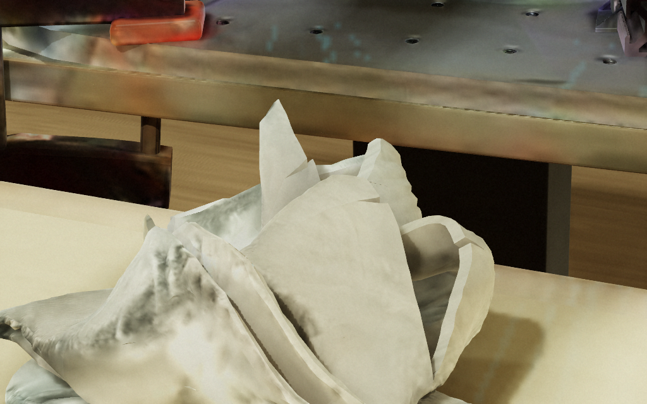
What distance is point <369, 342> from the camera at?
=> 662 mm
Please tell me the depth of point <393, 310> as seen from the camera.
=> 667 mm
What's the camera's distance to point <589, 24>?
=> 939 mm
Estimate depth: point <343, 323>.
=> 662 mm
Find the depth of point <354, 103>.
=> 912 mm
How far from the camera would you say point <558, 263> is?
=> 1076 mm
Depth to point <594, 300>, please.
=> 788 mm
